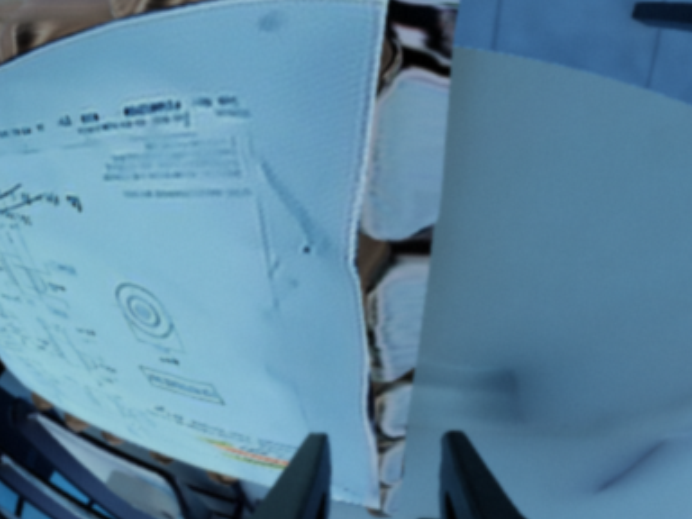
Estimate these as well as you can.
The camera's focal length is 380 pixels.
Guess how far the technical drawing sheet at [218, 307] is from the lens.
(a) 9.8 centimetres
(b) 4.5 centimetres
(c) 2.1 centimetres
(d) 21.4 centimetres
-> a
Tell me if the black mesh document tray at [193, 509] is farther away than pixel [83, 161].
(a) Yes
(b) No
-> a
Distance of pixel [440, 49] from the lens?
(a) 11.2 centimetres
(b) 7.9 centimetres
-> b
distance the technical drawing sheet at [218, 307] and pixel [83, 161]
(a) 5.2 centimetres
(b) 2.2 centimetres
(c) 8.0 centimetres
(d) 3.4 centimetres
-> a
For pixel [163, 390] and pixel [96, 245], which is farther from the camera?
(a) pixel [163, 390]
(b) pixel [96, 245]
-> a
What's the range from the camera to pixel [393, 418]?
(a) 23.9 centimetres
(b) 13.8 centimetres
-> b
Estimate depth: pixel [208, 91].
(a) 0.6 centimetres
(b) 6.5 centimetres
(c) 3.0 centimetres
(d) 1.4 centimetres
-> b
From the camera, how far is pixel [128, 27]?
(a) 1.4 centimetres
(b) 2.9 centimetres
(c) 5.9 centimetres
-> c
